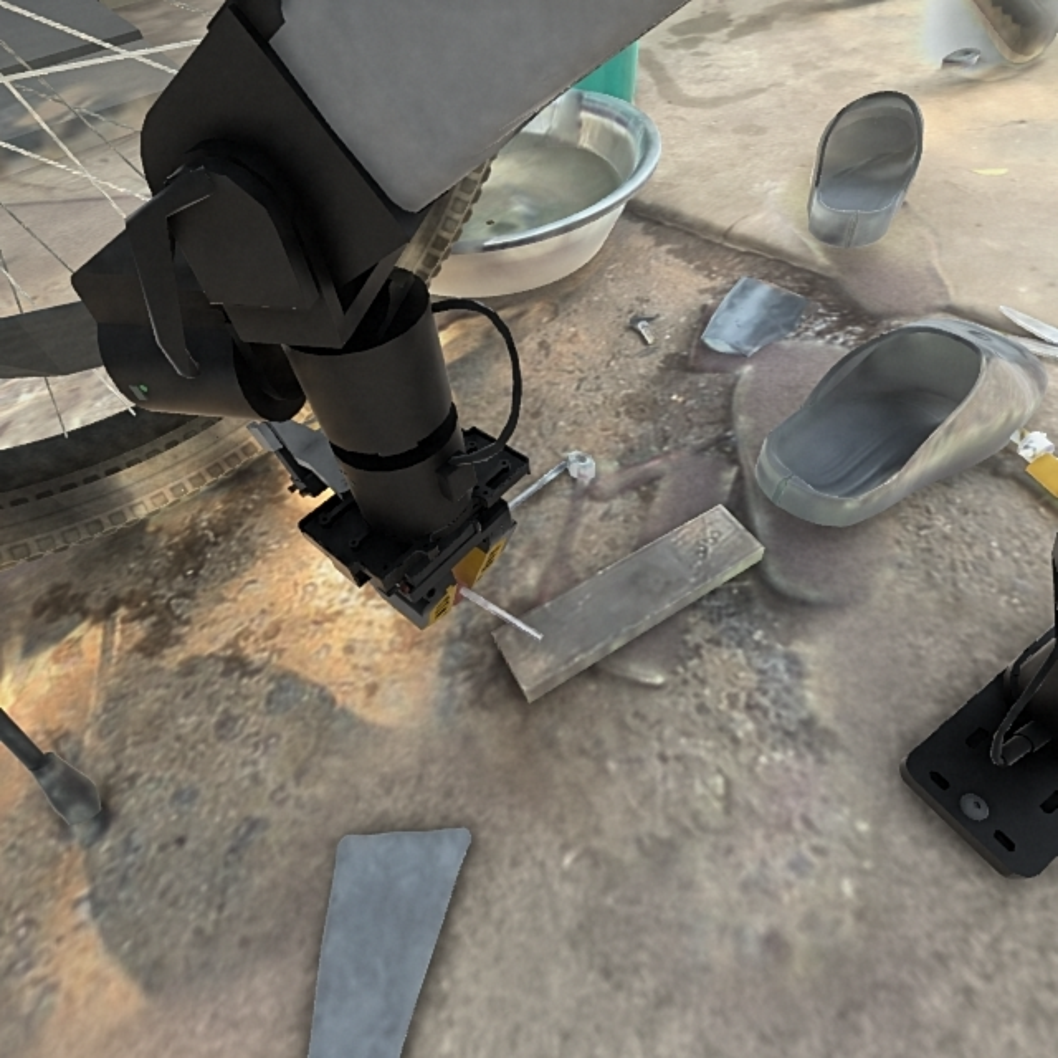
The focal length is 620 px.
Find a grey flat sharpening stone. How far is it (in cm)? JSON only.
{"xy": [615, 599], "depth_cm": 41.3}
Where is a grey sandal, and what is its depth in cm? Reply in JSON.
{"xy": [876, 162], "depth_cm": 68.9}
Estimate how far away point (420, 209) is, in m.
0.166
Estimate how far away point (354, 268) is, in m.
0.174
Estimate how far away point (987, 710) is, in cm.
34.4
